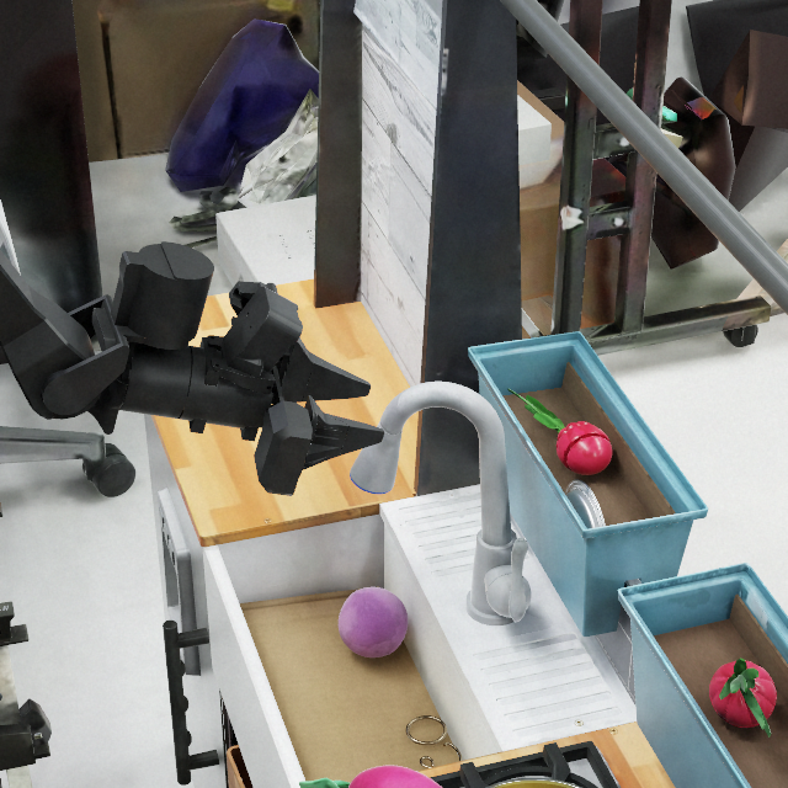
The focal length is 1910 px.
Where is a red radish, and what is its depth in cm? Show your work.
Pixel: (751, 683)
Edges: (710, 683), (775, 704)
Size in pixels = sqrt((775 - 710)**2 + (704 - 683)**2) = 68 px
Actual size ~ 4.5 cm
Distance from the camera = focal length * actual size / size in pixels = 1910 * 4.5 / 68 = 126.4 cm
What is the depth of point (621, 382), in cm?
292.2
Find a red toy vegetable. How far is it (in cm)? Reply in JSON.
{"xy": [581, 436], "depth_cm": 153.0}
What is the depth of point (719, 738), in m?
1.287
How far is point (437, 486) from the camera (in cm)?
172.7
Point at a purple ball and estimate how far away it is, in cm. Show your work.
Pixel: (363, 624)
Edges: (373, 587), (373, 657)
Size in pixels = 657 - 587 = 70 px
Actual size ~ 6.1 cm
Distance from the camera = focal length * actual size / size in pixels = 1910 * 6.1 / 70 = 166.4 cm
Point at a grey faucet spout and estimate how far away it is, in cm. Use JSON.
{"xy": [372, 472], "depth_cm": 151.6}
